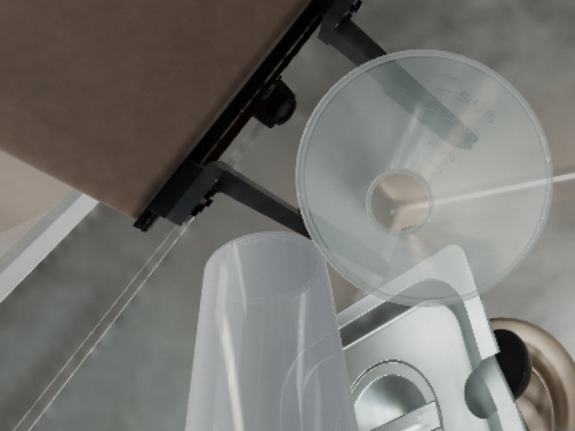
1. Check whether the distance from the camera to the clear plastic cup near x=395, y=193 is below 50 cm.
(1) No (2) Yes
2
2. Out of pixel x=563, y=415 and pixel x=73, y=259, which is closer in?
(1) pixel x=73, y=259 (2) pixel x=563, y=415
2
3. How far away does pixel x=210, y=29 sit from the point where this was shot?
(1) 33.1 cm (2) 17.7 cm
2
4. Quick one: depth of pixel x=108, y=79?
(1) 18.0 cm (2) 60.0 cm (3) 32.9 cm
1
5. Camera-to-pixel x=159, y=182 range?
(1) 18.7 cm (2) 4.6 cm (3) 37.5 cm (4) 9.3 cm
1
